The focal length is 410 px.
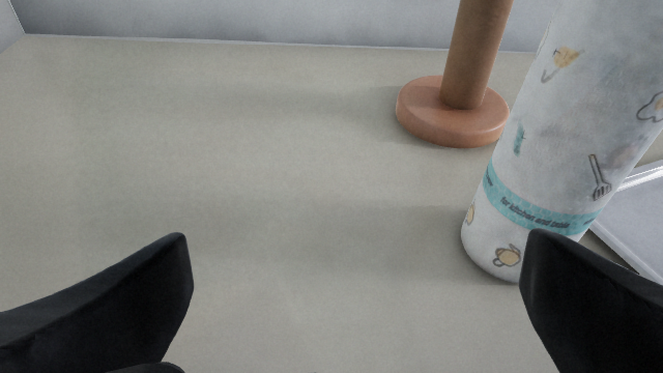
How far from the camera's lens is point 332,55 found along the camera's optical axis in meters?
0.604

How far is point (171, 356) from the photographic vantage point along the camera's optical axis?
0.273 metres

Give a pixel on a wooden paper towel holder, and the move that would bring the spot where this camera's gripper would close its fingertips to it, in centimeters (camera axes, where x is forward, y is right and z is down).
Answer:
(483, 126), offset (31.6, 15.6, -8.7)

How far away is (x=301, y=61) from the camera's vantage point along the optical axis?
586 millimetres

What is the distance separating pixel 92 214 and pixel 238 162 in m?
0.138

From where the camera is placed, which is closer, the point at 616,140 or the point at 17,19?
the point at 616,140

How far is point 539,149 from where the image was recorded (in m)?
0.251

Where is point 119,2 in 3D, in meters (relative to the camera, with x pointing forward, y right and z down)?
(0.588, -0.302, -0.262)

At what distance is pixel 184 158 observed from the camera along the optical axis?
0.423 m

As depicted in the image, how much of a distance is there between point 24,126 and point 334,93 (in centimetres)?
35.2

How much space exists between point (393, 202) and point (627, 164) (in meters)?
0.187

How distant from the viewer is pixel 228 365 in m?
0.270

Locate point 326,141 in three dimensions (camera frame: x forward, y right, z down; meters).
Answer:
(0.451, -0.005, -0.049)

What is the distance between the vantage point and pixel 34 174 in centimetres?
39.8

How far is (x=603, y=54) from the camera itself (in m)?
0.205

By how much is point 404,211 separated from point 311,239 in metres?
0.091

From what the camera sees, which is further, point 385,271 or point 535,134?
point 385,271

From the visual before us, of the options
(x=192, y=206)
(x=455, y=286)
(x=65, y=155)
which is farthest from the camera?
(x=65, y=155)

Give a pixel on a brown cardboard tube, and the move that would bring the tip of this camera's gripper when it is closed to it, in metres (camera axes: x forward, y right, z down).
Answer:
[463, 57], offset (0.300, 0.130, -0.156)
